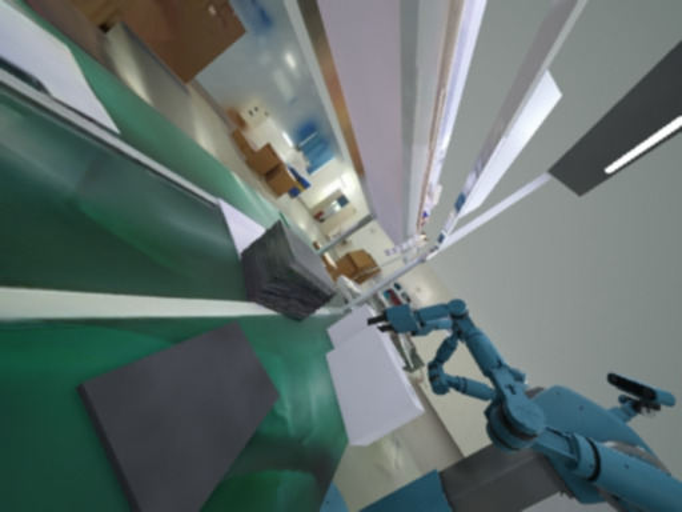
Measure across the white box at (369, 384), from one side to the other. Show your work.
True size ~ 22.5 cm
Opposite edges: (338, 401), (401, 368)
Apparent size = sqrt((401 - 338)**2 + (401 - 368)**2) = 71 px
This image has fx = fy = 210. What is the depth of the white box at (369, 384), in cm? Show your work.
Distance from the camera = focal length * true size / apparent size = 210 * 22.5 / 71 = 66.5 cm
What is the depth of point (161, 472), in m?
0.24
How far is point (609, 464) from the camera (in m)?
0.43
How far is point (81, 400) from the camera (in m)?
0.22
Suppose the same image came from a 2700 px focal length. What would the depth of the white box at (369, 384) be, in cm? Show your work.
Distance from the camera = focal length * true size / apparent size = 2700 * 22.5 / 71 = 855.6 cm
